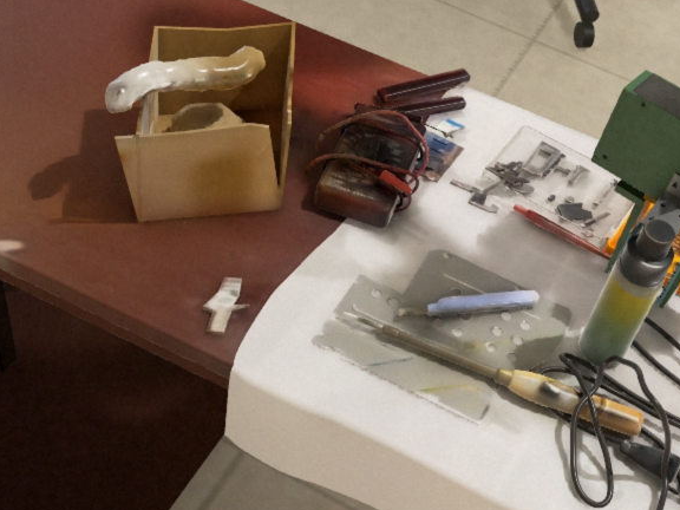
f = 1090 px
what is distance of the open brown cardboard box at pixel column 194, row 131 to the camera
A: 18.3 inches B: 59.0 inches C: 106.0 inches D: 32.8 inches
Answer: D
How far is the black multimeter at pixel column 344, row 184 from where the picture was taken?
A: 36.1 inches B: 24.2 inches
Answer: A
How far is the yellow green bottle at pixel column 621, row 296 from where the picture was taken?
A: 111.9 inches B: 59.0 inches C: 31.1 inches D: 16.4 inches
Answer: C
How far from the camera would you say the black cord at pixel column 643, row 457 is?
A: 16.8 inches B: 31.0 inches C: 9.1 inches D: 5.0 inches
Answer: B
